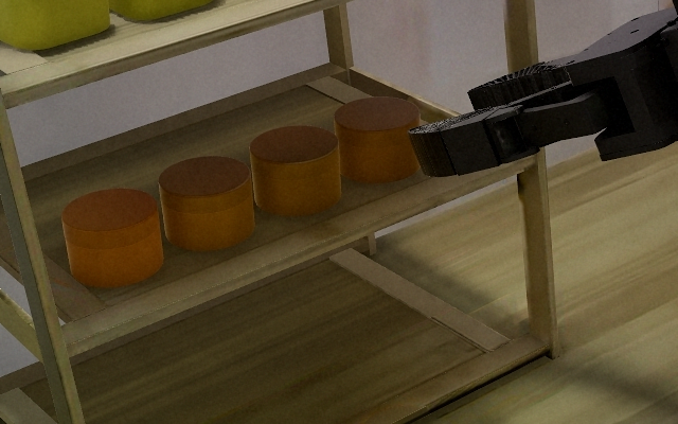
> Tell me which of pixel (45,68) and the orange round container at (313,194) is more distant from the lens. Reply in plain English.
The orange round container at (313,194) lies farther out.
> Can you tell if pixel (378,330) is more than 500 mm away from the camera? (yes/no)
yes
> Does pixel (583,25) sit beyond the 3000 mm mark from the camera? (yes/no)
no
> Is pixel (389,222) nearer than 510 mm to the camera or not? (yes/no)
no
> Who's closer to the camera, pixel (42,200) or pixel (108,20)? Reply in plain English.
Pixel (108,20), I think.
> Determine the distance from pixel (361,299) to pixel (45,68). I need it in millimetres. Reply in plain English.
The distance is about 374 mm.
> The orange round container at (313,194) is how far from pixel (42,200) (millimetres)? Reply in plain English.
Looks like 171 mm.
